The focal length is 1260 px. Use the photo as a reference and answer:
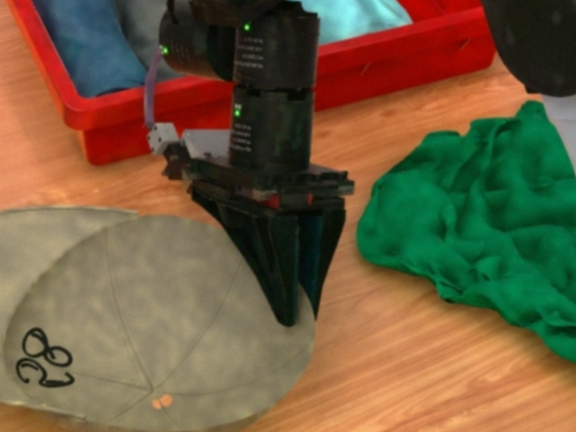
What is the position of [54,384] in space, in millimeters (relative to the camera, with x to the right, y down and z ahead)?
(-165, 119, 890)

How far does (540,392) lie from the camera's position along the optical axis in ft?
3.010

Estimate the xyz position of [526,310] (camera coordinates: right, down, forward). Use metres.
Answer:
(0.177, 0.070, 0.934)

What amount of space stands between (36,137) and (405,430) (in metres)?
0.427

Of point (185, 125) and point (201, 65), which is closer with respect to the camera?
point (201, 65)

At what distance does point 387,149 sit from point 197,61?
271 millimetres

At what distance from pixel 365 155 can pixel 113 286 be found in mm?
277

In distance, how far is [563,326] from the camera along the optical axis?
0.930 meters

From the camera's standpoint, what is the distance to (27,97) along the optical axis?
3.718 feet

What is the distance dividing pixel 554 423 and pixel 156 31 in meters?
0.487

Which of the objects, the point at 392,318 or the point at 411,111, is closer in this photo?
the point at 392,318

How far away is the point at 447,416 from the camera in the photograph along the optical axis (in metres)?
0.898

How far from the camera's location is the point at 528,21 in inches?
25.27

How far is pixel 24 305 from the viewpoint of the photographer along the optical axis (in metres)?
0.904

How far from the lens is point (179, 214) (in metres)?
1.034

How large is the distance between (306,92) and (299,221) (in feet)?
0.290

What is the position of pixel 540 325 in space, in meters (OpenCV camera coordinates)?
(0.186, 0.081, 0.927)

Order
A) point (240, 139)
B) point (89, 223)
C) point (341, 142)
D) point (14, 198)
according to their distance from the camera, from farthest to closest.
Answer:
point (341, 142), point (14, 198), point (89, 223), point (240, 139)

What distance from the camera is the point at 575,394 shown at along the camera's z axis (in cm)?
91.8

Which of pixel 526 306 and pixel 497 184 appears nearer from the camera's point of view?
pixel 526 306

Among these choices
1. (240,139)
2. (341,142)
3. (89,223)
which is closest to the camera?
(240,139)

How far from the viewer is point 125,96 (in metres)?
1.011

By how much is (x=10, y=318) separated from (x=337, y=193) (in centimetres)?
24.7
